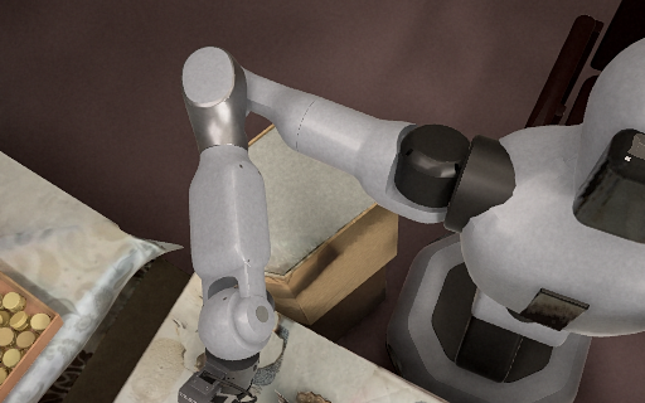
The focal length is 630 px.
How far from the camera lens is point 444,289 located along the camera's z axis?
5.583 feet

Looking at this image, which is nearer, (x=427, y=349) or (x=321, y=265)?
(x=321, y=265)

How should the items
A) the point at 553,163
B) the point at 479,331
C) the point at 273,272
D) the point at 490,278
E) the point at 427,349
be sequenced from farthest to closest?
1. the point at 427,349
2. the point at 479,331
3. the point at 273,272
4. the point at 490,278
5. the point at 553,163

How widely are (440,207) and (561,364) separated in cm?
97.5

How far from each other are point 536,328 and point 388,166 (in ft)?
1.608

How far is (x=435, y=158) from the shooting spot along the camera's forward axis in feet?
2.631

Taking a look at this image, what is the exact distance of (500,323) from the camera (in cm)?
114.6

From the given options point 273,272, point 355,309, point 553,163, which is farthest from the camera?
point 355,309

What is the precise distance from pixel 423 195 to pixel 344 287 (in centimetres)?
70.3

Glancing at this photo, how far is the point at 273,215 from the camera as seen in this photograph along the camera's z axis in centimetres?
119.3

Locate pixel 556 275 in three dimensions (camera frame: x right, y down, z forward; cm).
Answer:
(28.2, 8.9, 76.0)

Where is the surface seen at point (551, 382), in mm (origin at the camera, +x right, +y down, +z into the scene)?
(578, 457, 1589)

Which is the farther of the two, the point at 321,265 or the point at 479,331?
the point at 479,331

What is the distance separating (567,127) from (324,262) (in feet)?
1.952

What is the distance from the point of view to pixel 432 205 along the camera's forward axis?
83.8 cm

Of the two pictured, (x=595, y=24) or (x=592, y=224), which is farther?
(x=595, y=24)

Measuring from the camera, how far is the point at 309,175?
1.218 metres

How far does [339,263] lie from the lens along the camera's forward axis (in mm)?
1319

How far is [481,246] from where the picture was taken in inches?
31.38

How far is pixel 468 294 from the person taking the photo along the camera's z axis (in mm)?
1690

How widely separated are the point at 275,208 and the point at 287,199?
0.029 meters

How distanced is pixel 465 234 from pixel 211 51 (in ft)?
1.463

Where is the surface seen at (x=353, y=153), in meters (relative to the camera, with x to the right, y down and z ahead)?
(0.042, -0.066, 0.856)
